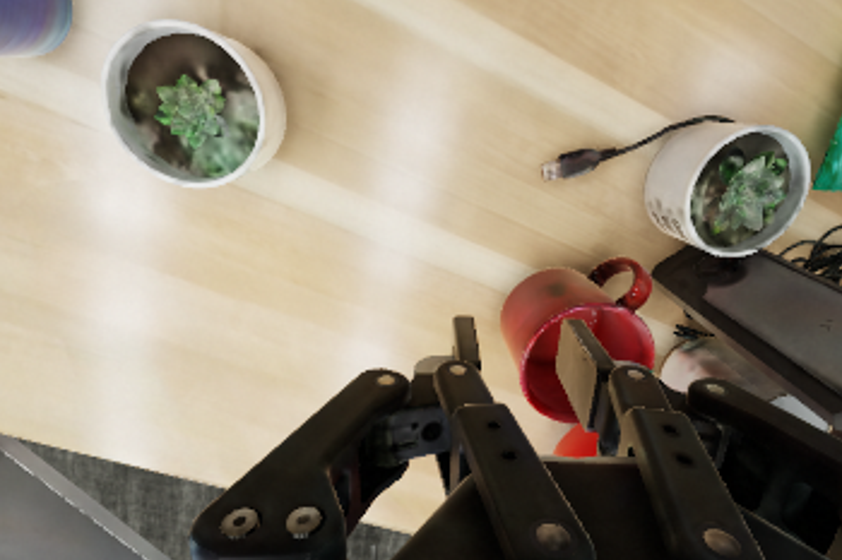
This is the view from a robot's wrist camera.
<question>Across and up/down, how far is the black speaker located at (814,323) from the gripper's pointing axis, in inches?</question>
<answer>Right by 7 inches; down by 1 inch.</answer>
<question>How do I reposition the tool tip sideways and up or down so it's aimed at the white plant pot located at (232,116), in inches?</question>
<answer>Left by 6 inches; up by 3 inches.</answer>
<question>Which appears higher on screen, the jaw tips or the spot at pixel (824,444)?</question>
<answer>In the image, the jaw tips appear higher than the spot at pixel (824,444).</answer>
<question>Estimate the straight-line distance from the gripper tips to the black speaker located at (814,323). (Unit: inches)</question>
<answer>8 inches.</answer>
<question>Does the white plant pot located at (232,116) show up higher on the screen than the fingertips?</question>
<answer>Yes.</answer>
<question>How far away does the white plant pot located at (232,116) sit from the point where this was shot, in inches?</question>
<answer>10 inches.</answer>
